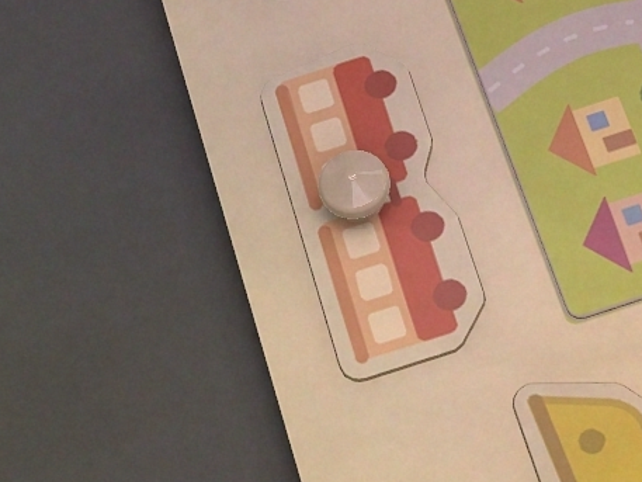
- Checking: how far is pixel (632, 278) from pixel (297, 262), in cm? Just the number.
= 5.8
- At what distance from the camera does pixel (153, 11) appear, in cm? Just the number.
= 32.8
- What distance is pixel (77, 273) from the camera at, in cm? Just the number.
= 30.9
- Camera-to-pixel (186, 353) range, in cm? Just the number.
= 29.9
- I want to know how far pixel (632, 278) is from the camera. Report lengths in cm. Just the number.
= 28.4
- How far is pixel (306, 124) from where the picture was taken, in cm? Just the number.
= 30.5
